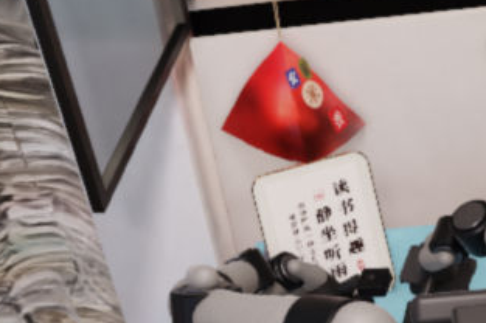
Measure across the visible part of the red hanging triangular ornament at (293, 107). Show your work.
True span: about 21.5 cm
Edges: (248, 79), (348, 141)
Apparent span = sqrt((348 - 248)^2 + (141 - 79)^2) = 118 px
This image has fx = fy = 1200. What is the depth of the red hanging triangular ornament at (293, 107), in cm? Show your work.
Depth = focal length * true span / apparent span = 1200 * 21.5 / 118 = 218.6 cm
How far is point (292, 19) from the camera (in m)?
2.138
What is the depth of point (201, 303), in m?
1.415
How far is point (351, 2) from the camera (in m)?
2.092
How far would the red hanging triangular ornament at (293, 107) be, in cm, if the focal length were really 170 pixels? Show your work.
Depth = focal length * true span / apparent span = 170 * 21.5 / 118 = 31.0 cm
